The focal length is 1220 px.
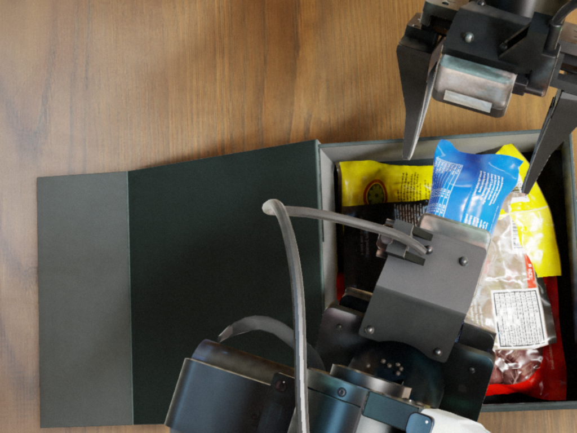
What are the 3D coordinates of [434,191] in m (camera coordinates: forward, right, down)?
(0.794, 0.095, -0.016)

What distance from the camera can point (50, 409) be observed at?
96.8 cm

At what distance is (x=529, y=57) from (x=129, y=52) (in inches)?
17.71

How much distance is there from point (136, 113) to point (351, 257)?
0.720ft

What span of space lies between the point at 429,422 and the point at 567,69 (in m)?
0.272

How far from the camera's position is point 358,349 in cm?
71.2

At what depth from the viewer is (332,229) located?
0.932m

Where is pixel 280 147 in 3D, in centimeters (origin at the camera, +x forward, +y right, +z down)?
(90.0, -0.6, -5.1)

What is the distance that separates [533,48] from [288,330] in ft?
0.663

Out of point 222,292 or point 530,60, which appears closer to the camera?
point 530,60

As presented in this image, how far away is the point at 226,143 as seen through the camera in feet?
3.202

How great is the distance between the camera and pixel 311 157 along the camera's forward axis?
2.899ft

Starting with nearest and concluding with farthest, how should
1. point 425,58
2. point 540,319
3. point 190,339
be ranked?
point 425,58 < point 540,319 < point 190,339

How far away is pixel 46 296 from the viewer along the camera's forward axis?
3.217 feet

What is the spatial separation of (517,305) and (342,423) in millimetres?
366

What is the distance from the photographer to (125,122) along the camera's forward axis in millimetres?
991

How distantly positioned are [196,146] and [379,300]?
1.087ft

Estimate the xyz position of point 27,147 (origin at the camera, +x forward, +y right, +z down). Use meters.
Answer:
(1.002, -0.214, -0.056)

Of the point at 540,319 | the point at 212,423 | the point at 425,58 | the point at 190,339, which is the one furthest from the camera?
the point at 190,339

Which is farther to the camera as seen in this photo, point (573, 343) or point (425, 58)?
point (573, 343)

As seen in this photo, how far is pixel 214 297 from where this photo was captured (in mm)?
923

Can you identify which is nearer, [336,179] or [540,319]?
[540,319]

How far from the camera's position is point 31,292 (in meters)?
0.986
